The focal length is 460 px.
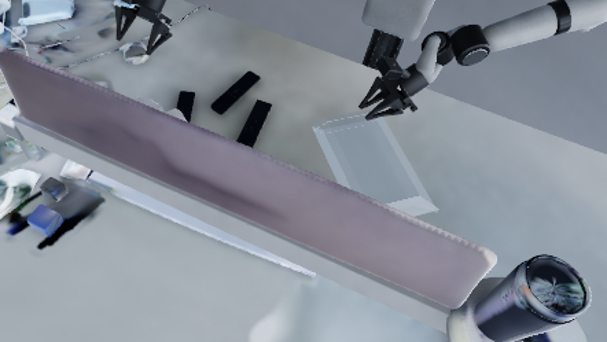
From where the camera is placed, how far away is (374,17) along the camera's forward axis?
133.7cm

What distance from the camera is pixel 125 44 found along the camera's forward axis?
3.664ft

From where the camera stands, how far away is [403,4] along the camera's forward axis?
4.195 feet

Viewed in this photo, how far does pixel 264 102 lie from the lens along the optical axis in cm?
107.8

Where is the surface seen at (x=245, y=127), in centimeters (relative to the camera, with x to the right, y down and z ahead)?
(-13.3, -9.9, 102.8)

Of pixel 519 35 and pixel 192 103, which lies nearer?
pixel 519 35

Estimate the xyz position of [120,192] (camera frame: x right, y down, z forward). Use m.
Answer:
(-0.370, 0.044, 0.892)

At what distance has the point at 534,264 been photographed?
2.045 feet

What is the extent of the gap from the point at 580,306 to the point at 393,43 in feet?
3.601

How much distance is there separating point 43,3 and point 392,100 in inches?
36.38

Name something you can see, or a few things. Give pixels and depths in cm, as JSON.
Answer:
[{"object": "black remote control", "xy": [250, 124], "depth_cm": 103.5}, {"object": "black cylinder", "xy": [504, 311], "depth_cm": 63.9}]

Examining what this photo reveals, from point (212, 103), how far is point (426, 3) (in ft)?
2.061

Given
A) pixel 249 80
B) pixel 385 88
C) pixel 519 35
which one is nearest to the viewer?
pixel 519 35

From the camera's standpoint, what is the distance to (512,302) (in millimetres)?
619

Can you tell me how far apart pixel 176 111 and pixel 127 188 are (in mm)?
275

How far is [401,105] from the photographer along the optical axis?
1014mm

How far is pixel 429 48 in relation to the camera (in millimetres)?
979

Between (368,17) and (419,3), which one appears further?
(368,17)
